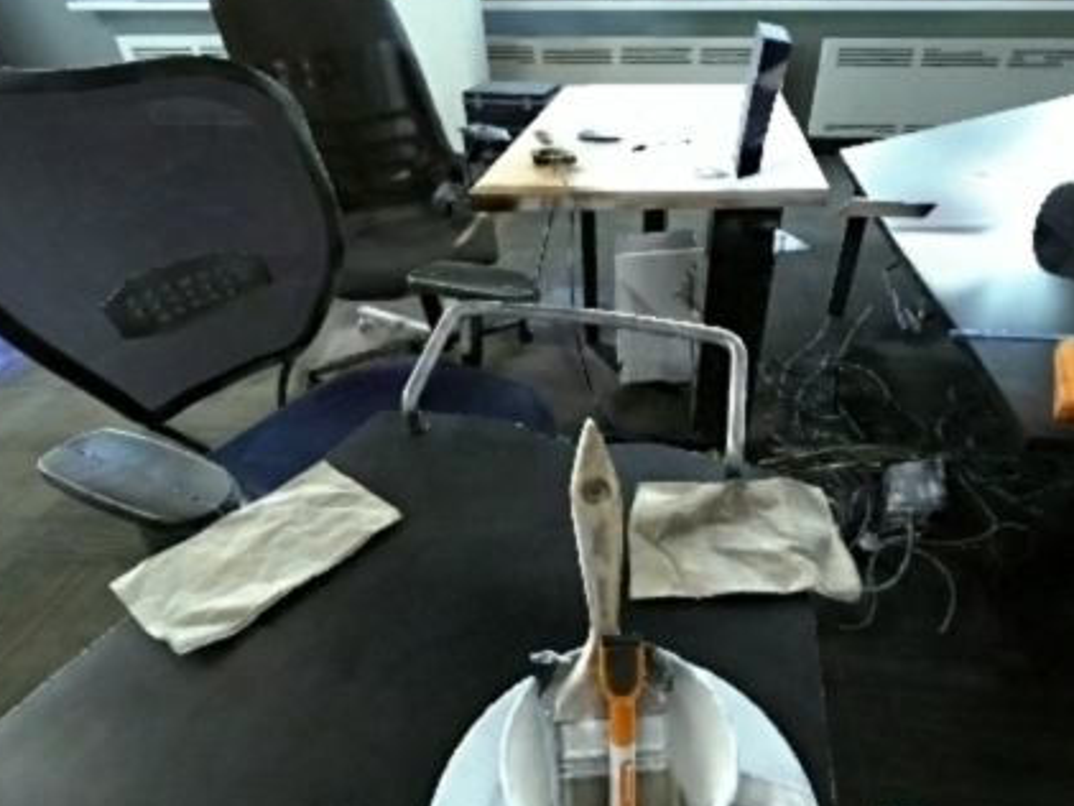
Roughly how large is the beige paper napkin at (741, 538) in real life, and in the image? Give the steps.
Real span ≈ 15.9 cm
Opposite edges: (628, 537), (841, 539)
Span in the image = sqrt((841 - 628)^2 + (539 - 537)^2) = 213 px
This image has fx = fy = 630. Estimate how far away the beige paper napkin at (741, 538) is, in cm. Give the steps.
Depth = focal length * real span / span in the image = 630 * 15.9 / 213 = 47.0 cm
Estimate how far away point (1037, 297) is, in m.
1.126
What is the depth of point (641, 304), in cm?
152.8
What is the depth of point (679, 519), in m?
0.457
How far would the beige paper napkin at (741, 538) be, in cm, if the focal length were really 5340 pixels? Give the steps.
Depth = focal length * real span / span in the image = 5340 * 15.9 / 213 = 398.6 cm
